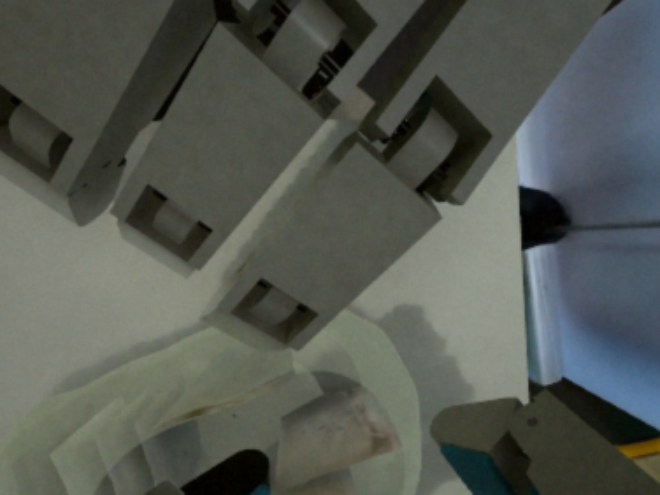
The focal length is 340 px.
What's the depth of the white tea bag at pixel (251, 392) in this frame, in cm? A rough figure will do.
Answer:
~13 cm.
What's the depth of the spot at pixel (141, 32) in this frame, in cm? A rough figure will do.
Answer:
~7 cm.
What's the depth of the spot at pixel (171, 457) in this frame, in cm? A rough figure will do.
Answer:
~14 cm.
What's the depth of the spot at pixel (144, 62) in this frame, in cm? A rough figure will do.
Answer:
~7 cm.
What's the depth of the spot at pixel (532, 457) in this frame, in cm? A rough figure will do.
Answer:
~8 cm.
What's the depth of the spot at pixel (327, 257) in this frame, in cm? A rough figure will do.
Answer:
~8 cm.
